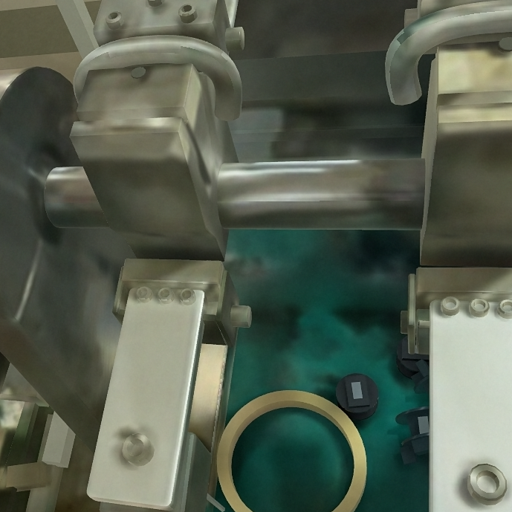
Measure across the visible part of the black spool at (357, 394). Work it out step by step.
Physical size: about 3.4 cm
Opposite edges: (357, 373), (357, 420)
Size in pixels = 420 - 373 = 47 px
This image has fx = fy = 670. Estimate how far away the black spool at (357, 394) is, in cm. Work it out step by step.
Depth = focal length * physical size / size in pixels = 670 * 3.4 / 47 = 48.5 cm
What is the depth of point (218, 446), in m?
0.483
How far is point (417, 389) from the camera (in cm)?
46.5
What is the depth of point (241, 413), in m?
0.490
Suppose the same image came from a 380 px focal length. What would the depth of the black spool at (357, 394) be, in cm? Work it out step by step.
Depth = focal length * physical size / size in pixels = 380 * 3.4 / 47 = 27.5 cm
